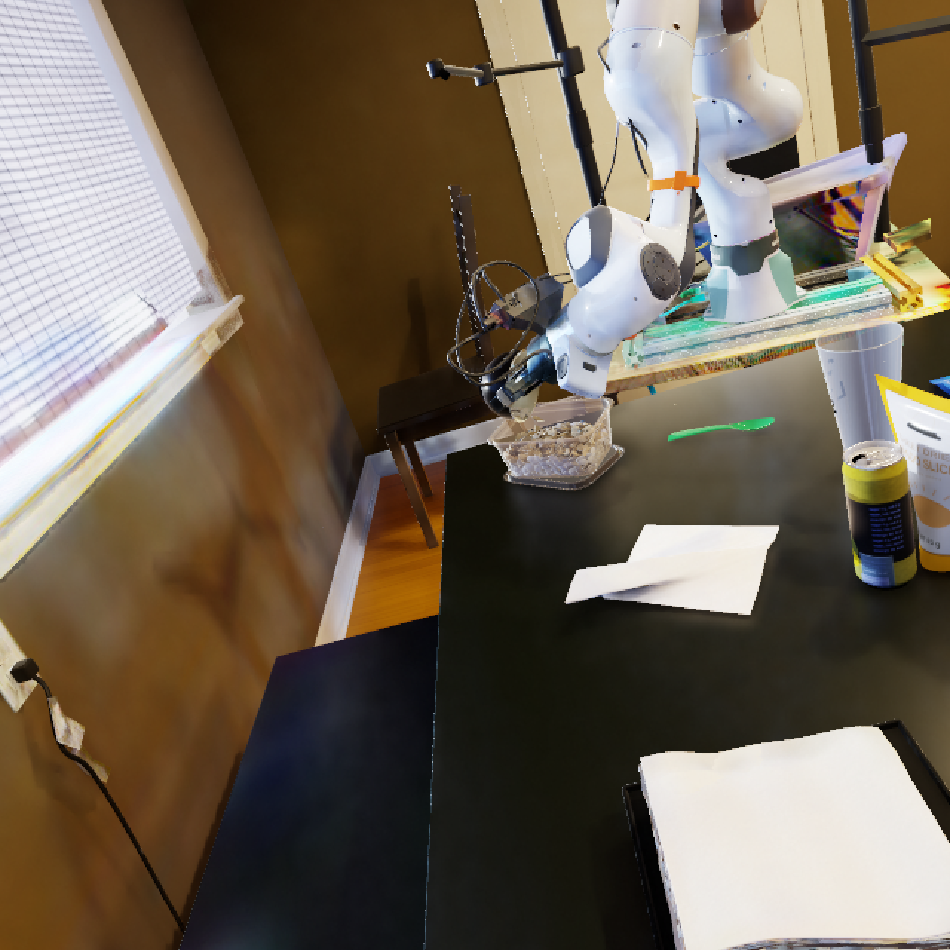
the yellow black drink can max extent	15.0 cm
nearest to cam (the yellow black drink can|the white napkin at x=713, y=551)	the yellow black drink can
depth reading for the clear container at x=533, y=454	123.6 cm
